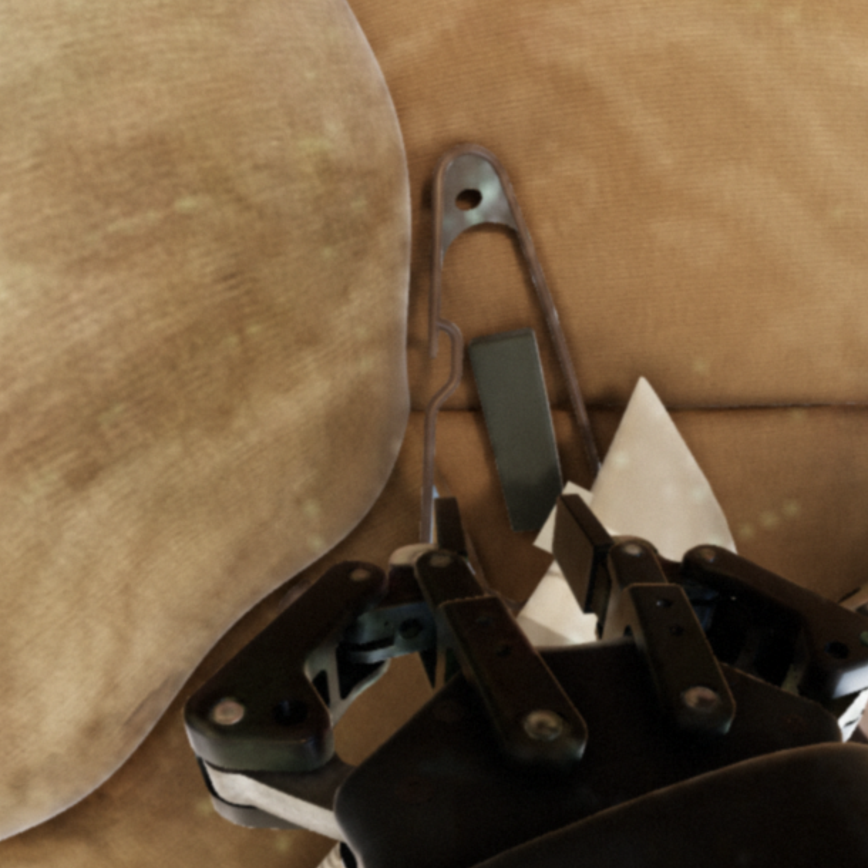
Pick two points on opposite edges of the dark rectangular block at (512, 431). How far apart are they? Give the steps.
Actual size ~ 4.2 cm
Edge pixels: (489, 436), (551, 424)
Size in pixels = sqrt((551 - 489)**2 + (436 - 424)**2) = 63 px
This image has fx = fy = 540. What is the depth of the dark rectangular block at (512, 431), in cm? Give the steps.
Depth = focal length * actual size / size in pixels = 540 * 4.2 / 63 = 36.0 cm
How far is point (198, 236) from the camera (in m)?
0.157
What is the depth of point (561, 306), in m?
0.321
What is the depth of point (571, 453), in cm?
36.3
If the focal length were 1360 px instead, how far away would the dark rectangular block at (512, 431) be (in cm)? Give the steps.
Depth = focal length * actual size / size in pixels = 1360 * 4.2 / 63 = 90.7 cm
